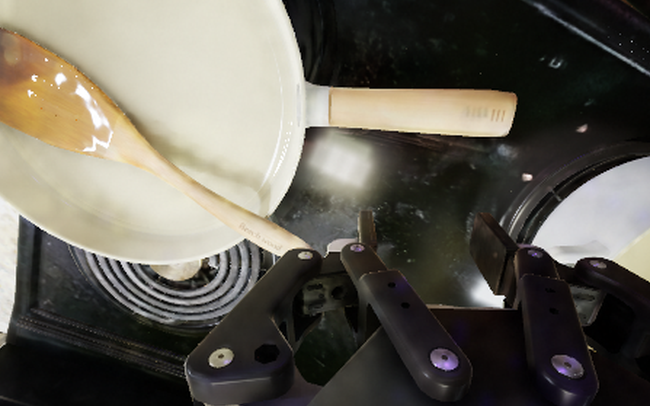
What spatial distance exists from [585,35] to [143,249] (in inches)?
17.15

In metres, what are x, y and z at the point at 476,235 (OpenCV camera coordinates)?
(0.073, 0.016, 0.154)

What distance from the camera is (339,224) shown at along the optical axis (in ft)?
1.18

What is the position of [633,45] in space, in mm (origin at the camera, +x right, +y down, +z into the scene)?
(259, -130, 275)

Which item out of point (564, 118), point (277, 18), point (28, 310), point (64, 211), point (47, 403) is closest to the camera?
point (277, 18)

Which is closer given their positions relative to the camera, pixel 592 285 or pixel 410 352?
pixel 410 352

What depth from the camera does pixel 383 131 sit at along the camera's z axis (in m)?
0.32

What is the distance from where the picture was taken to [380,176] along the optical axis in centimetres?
33.7

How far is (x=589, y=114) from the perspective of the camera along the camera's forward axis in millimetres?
298

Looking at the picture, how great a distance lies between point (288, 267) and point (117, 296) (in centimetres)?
38.1

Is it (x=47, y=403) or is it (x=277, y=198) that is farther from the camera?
(x=47, y=403)

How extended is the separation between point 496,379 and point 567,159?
326 millimetres

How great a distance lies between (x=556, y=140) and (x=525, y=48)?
89mm

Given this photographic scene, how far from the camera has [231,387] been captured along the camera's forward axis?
0.230ft

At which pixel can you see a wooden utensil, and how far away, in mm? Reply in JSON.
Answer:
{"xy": [122, 143], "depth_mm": 307}

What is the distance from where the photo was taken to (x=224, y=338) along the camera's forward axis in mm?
80

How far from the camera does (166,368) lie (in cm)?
43.8

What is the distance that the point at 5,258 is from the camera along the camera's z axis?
0.47 m
